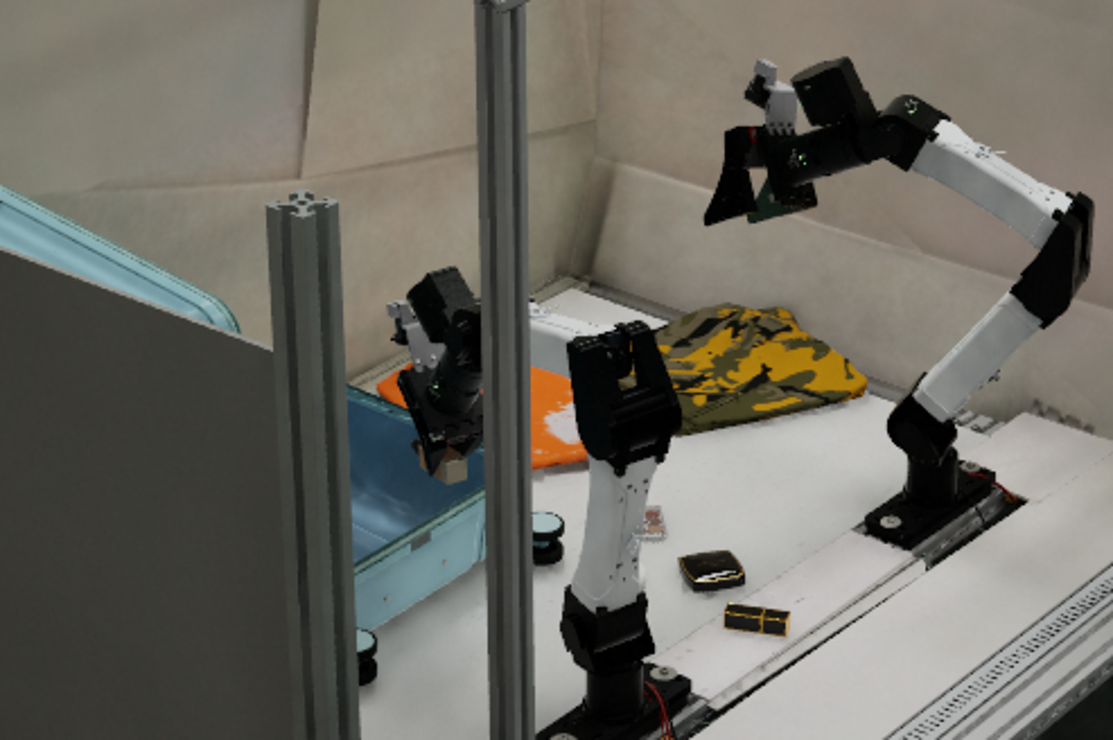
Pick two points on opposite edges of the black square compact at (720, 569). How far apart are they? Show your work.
Real span ≈ 7.4 cm
Edge pixels: (681, 575), (742, 567)
Span in pixels = √((742 - 681)² + (575 - 567)²) = 62 px
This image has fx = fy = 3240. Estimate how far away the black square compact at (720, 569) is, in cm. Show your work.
Distance = focal length · real span / span in pixels = 3240 · 7.4 / 62 = 386.7 cm
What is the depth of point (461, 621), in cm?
372.3
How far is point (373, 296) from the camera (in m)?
4.30
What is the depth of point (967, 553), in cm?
387.9
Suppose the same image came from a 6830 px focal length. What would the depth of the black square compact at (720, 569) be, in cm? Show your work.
Distance = focal length · real span / span in pixels = 6830 · 7.4 / 62 = 815.2 cm
